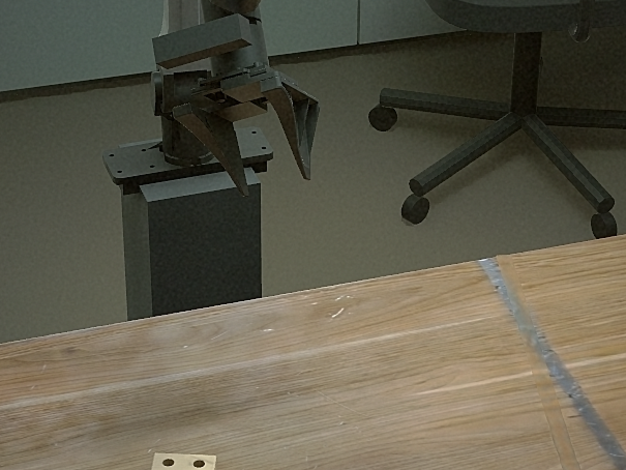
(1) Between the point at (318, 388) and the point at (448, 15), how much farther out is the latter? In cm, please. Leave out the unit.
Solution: 168
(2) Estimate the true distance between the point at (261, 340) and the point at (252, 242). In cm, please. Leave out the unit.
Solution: 33
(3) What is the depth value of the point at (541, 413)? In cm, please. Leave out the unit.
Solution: 214
